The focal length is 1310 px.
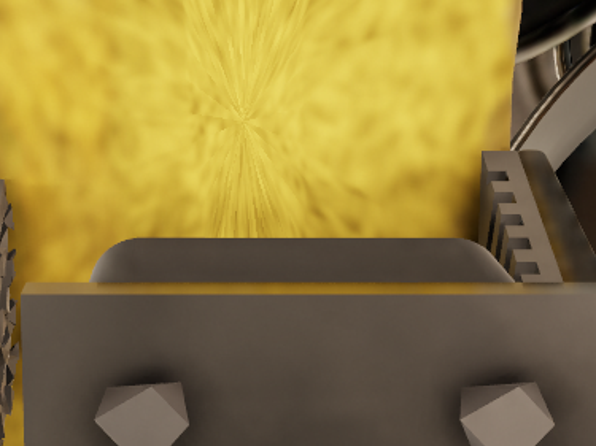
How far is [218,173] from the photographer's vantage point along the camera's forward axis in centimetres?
14.7

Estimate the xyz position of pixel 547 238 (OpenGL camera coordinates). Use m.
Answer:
(0.025, -0.002, -0.137)

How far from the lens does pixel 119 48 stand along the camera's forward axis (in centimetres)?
14.0

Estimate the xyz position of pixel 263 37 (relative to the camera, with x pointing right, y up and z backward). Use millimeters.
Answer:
(-4, 20, -142)

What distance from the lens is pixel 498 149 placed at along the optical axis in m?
0.15

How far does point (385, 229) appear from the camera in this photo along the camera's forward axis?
0.492 ft

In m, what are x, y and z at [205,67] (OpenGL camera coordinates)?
(-0.010, 0.017, -0.143)

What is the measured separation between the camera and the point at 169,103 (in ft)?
0.47

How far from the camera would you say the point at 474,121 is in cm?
14.8

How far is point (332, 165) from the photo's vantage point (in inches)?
5.79

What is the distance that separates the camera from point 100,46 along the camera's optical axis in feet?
0.46

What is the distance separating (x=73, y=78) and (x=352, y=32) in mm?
31

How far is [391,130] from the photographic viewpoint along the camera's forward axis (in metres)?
0.15
